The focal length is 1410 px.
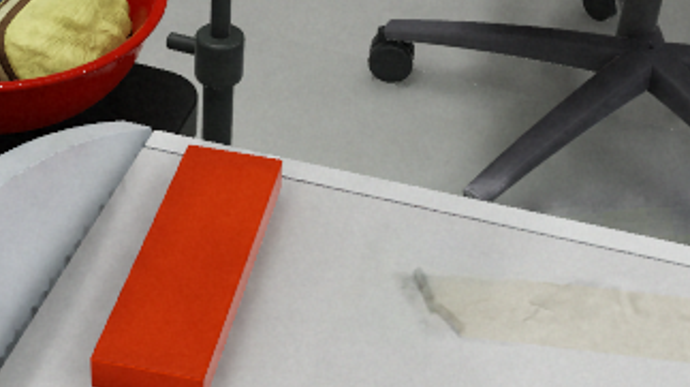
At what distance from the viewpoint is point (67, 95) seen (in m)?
0.605

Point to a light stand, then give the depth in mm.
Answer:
[223, 41], 949 mm

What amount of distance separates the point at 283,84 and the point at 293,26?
14.7cm

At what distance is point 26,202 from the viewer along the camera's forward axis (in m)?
0.360

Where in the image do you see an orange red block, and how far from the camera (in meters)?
(206, 268), 0.377 meters

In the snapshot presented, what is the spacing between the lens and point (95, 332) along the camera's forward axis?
37.1 cm

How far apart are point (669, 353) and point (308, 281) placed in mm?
99

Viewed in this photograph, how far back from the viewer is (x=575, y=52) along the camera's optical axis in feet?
5.802

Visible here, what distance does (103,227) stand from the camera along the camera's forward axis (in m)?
0.404

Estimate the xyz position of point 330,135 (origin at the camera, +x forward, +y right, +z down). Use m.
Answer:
(1.822, -0.019, -0.074)

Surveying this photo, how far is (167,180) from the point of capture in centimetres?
42.3

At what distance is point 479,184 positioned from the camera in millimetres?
1620

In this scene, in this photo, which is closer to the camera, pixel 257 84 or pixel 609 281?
pixel 609 281

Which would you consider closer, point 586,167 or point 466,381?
point 466,381

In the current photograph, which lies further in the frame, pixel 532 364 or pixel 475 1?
pixel 475 1

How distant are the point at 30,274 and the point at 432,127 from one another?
4.905 ft

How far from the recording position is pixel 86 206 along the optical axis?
1.324 feet

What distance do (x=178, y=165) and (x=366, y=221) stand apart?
0.188 ft

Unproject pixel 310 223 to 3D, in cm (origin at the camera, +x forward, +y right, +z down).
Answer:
(41.2, -1.0, 0.9)
